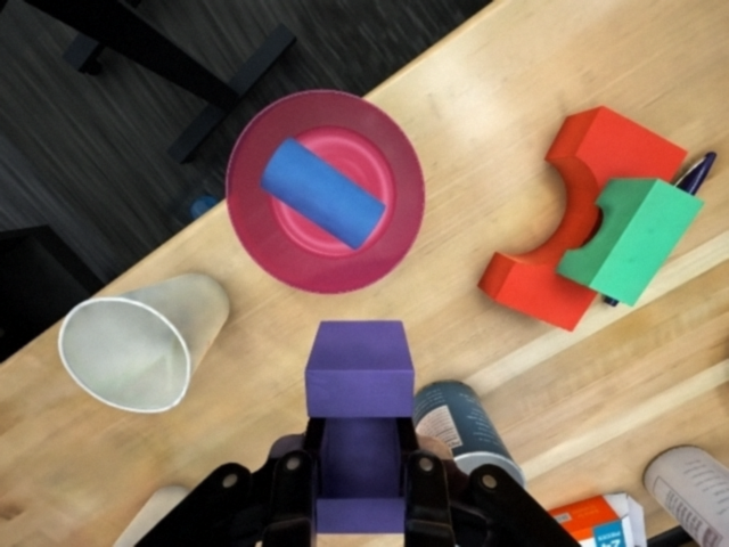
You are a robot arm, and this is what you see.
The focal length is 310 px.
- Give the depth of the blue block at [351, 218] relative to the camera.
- 19.7 centimetres
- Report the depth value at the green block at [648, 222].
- 19.2 centimetres
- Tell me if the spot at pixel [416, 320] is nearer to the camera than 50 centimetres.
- yes
